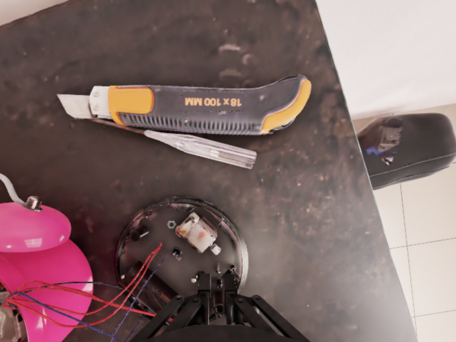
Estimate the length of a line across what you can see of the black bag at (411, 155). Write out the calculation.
Real span ≈ 27.6 cm
Opposite edges: (399, 114), (418, 178)
Apparent span = sqrt((418 - 399)^2 + (178 - 114)^2) = 67 px
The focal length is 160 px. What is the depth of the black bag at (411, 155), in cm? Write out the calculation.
Depth = focal length * real span / apparent span = 160 * 27.6 / 67 = 65.9 cm
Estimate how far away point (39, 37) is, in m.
0.14
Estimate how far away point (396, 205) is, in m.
0.87
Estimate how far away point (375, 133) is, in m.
0.65
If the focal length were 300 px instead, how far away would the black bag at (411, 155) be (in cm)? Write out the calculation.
Depth = focal length * real span / apparent span = 300 * 27.6 / 67 = 123.6 cm
